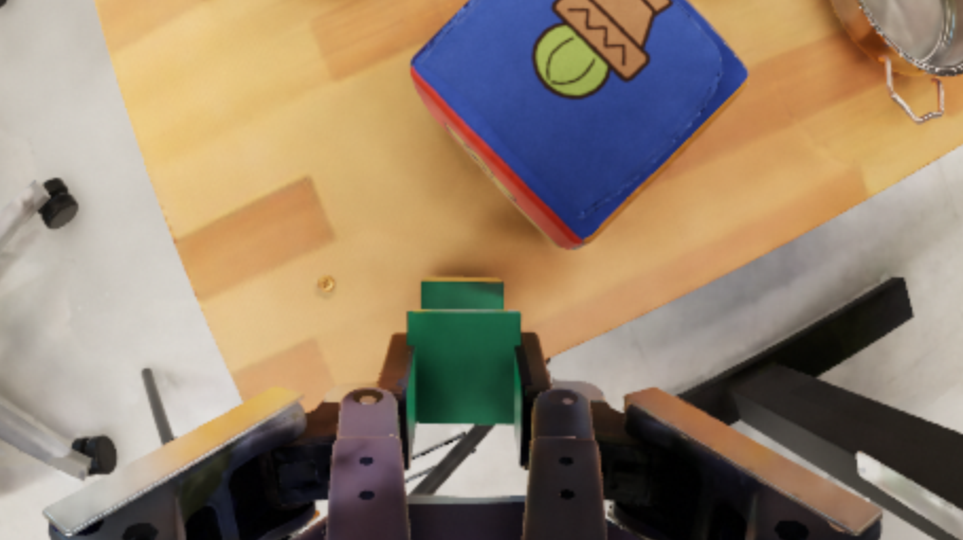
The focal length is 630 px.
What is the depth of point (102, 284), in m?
0.819
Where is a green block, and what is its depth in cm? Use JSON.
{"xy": [458, 382], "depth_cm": 15.9}
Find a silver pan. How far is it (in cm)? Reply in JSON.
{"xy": [945, 24], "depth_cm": 25.1}
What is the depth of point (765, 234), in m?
0.253
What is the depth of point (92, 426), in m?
0.821
